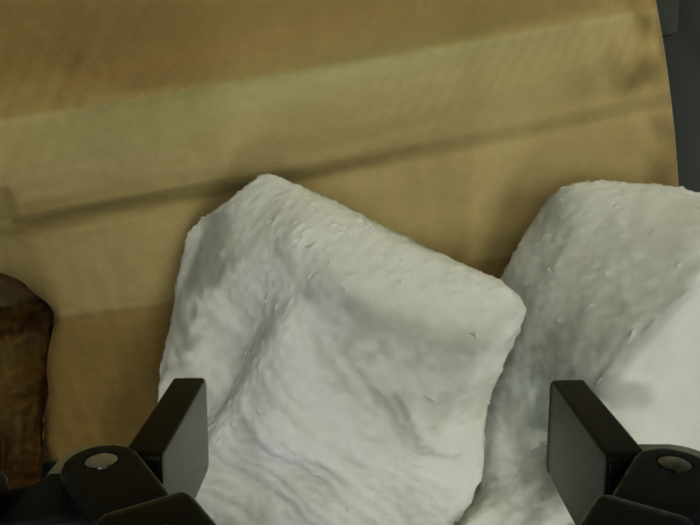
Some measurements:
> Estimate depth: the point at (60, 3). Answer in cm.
22.0
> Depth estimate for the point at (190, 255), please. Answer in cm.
22.9
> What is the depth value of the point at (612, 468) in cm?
12.2
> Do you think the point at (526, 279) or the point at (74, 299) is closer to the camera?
point at (526, 279)
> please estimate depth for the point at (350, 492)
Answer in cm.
21.4
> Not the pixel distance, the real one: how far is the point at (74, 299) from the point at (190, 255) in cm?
4.5
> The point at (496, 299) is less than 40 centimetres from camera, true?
yep
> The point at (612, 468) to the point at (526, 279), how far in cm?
9.3
